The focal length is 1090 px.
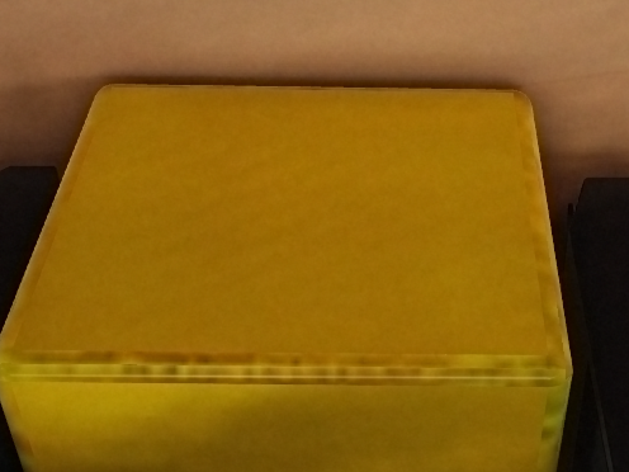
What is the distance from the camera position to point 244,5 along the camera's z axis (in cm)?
7.2

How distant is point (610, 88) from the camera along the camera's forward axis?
7.4 centimetres

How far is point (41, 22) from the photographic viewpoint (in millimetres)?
73

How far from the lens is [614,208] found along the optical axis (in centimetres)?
7.2

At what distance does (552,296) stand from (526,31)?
0.071 ft

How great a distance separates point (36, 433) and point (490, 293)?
25 mm

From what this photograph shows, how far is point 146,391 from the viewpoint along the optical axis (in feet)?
0.184

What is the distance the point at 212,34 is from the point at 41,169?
0.050 feet

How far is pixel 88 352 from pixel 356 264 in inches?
0.59

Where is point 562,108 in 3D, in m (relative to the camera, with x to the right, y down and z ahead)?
(0.017, -0.009, 0.075)

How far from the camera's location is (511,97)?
72 millimetres

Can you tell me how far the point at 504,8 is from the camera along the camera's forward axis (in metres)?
0.070

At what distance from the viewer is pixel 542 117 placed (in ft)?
0.249

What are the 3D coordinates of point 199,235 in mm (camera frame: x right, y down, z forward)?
(-6, 0, 62)

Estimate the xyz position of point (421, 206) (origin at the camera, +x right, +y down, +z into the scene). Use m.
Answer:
(0.006, -0.002, 0.064)

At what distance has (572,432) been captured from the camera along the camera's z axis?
6.9 centimetres
